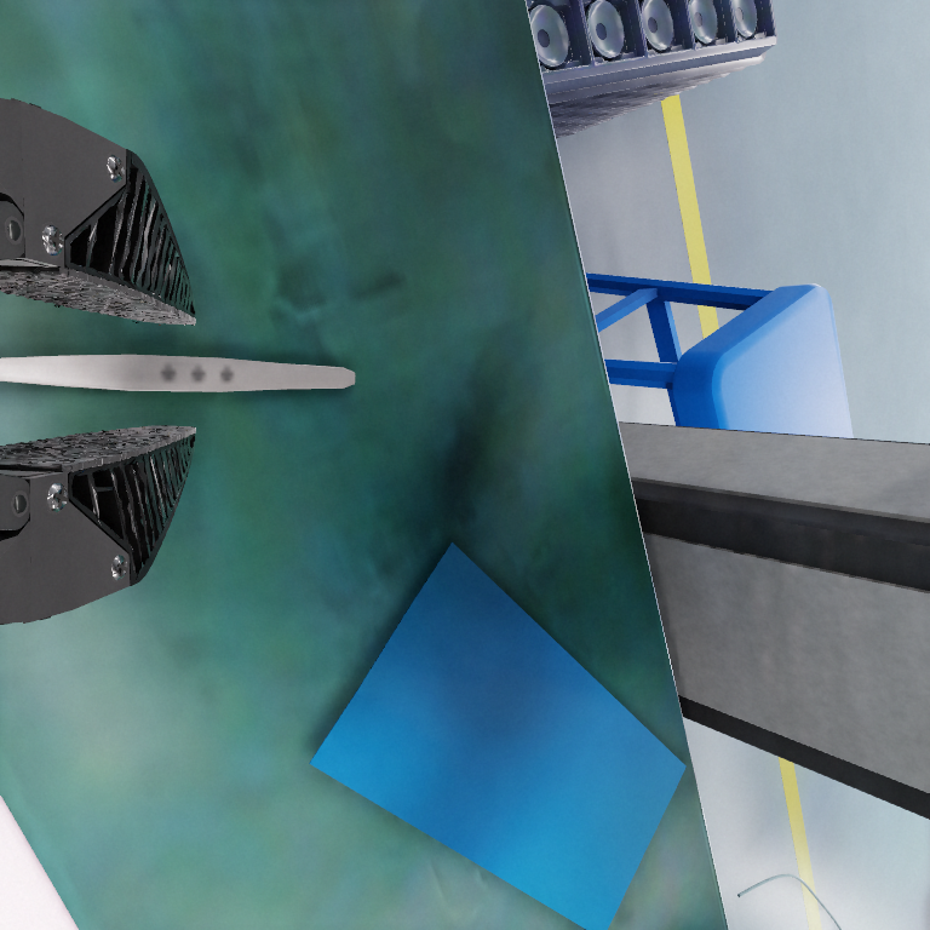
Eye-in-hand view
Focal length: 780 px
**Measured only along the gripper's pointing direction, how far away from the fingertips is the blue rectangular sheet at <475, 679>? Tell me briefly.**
Around 83 millimetres to go.

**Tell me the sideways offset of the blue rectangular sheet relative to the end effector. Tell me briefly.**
About 69 millimetres right, I think.

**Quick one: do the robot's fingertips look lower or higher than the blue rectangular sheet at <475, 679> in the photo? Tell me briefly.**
The robot's fingertips are higher in the photo.

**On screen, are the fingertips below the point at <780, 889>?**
No.

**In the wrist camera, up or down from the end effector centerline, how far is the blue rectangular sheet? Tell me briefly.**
Go 108 millimetres down.

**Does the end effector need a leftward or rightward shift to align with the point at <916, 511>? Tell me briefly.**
Right, no doubt.

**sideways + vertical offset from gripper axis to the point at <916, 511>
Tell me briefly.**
It's 241 millimetres right and 52 millimetres down.

